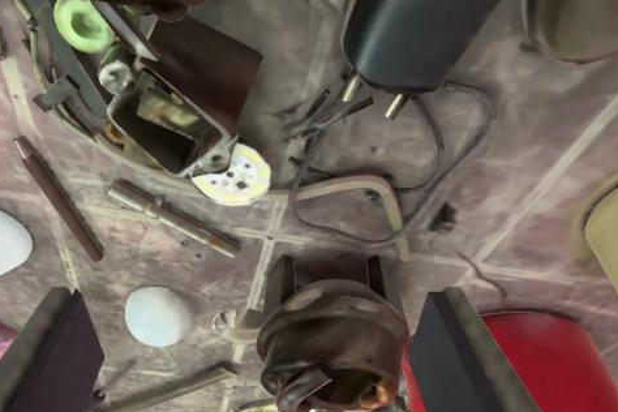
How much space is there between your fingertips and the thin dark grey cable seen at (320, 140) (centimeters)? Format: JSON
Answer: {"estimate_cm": 14}
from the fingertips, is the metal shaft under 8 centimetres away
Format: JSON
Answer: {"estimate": false}
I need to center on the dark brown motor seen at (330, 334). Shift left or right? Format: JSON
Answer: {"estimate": "right"}
